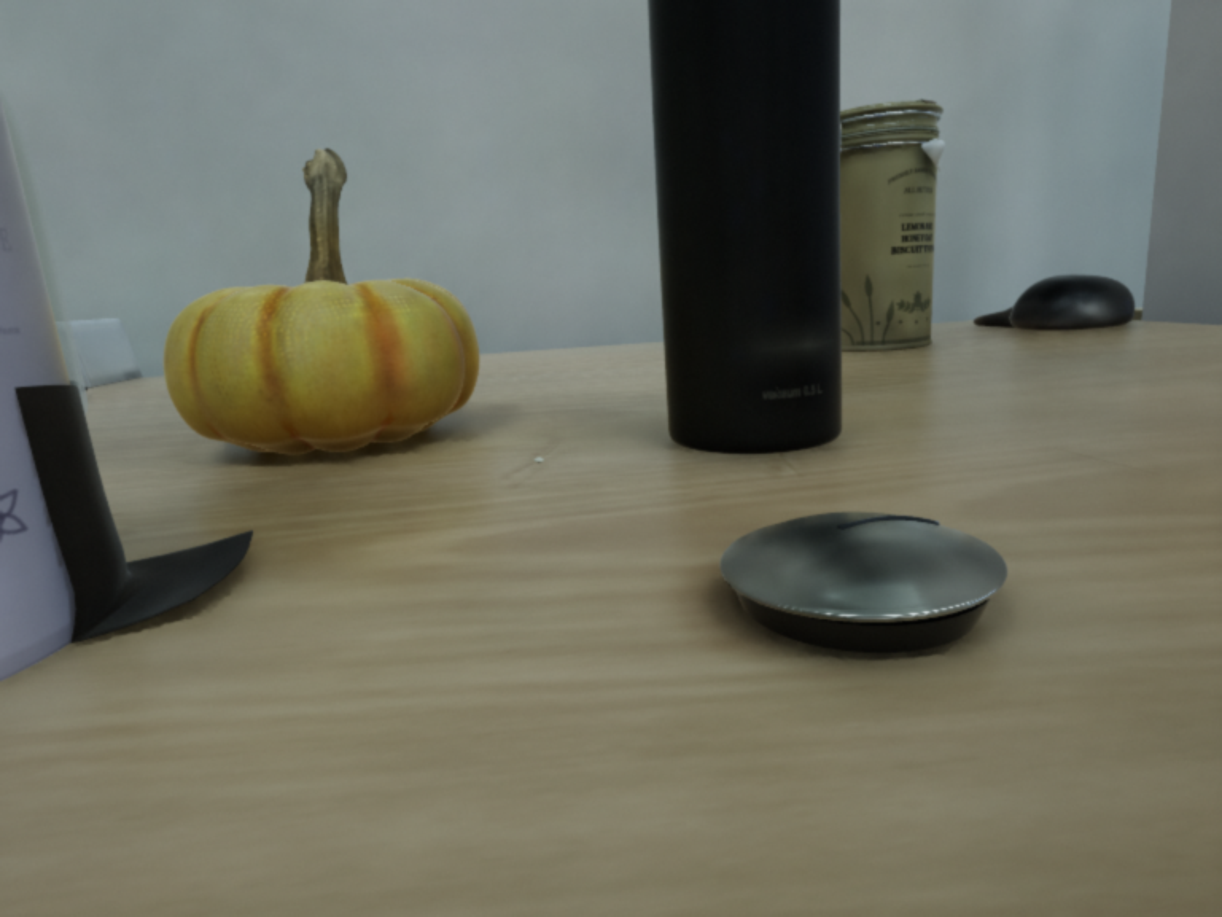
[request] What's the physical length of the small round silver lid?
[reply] Approx. 44 mm.
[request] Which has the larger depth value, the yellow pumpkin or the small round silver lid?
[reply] The yellow pumpkin.
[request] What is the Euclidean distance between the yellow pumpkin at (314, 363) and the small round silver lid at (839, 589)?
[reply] Approx. 212 mm.
